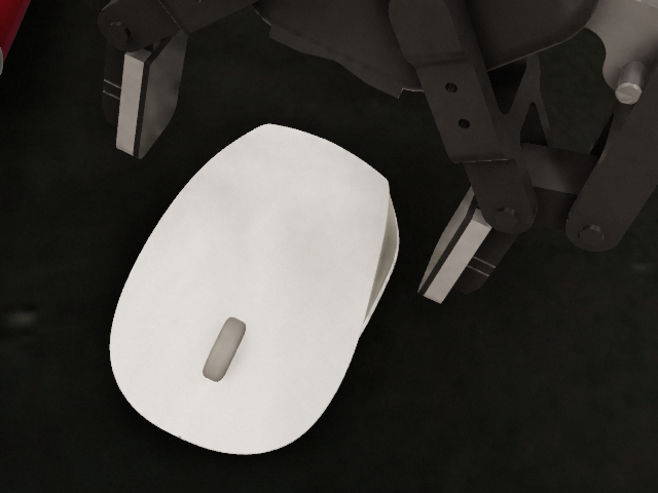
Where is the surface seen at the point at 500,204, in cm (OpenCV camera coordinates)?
(3.8, -0.9, 20.8)

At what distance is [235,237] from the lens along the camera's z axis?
231 millimetres

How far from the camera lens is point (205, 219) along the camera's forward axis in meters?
0.235

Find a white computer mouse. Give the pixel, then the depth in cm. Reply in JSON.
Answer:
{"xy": [290, 261], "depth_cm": 23.0}

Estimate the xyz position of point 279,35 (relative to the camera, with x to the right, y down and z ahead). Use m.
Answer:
(-0.011, -0.045, 0.198)

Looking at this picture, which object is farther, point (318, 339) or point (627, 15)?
point (318, 339)

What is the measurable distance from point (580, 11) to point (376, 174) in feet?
0.337

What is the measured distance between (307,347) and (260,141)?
6.0 cm

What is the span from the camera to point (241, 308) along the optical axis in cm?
22.6

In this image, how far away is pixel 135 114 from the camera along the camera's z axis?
233mm

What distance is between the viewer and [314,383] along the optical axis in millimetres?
230

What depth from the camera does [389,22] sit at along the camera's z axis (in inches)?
7.26

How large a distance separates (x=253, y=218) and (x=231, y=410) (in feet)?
0.157

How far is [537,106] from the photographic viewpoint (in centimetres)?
21.0

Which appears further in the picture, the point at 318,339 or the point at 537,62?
the point at 318,339

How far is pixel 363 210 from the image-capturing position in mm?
244

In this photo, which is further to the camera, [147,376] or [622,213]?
[147,376]
